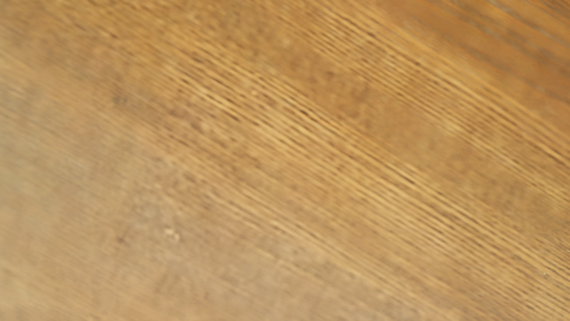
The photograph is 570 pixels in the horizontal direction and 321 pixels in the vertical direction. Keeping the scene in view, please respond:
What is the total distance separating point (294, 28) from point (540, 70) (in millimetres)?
102

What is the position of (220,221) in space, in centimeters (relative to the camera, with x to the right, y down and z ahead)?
(-2.6, 2.5, 27.1)

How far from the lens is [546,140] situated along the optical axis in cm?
27.6

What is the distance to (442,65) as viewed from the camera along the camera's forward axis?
0.891 feet

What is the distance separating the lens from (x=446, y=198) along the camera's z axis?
0.905 ft

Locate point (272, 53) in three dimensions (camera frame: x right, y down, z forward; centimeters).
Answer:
(-0.5, -4.3, 26.7)

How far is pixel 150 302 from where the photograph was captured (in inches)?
10.72

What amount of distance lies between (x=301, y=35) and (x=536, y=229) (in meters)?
0.126

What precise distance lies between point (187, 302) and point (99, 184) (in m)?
0.060

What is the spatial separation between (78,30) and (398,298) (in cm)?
16.8

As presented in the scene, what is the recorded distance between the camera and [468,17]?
0.271m

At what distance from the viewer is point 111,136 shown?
0.873ft

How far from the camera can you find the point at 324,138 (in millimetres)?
271

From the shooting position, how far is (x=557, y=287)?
28.2 centimetres

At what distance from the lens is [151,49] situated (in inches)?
10.41

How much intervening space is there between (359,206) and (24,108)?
5.47 inches

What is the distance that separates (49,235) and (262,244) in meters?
0.085

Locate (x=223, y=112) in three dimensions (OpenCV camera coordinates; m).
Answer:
(-0.025, -0.019, 0.268)
